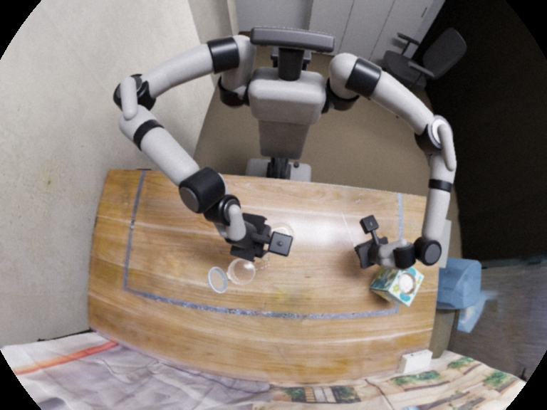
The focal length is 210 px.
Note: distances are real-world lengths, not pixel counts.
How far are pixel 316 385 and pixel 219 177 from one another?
76.9 centimetres

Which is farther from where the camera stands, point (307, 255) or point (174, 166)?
point (307, 255)

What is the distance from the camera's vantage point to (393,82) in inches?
14.32

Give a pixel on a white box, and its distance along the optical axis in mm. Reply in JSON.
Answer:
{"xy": [414, 363], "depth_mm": 535}

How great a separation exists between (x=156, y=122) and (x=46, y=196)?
1.899 ft

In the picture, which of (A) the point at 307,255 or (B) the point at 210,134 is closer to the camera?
(A) the point at 307,255

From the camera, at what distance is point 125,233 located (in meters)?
0.693

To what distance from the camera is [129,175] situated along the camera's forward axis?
0.755 m

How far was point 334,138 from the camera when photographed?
5.909ft

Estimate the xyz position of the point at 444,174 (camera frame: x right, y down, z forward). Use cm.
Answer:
(39.2, -6.9, 37.5)

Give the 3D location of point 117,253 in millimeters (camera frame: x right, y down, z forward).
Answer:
(-614, 193, 671)

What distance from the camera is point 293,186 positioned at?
29.65 inches

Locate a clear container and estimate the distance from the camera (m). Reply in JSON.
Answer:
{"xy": [239, 276], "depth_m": 0.668}

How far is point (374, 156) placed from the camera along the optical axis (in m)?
1.767

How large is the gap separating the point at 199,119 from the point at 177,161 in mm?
1646

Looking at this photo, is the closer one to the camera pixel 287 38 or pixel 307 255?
pixel 287 38

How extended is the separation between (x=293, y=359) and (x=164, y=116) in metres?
1.451

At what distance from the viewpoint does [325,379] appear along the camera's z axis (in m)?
0.572

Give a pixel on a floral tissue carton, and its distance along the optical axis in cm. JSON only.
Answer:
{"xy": [391, 276], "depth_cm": 57.1}

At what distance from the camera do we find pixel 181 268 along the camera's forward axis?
2.198 feet
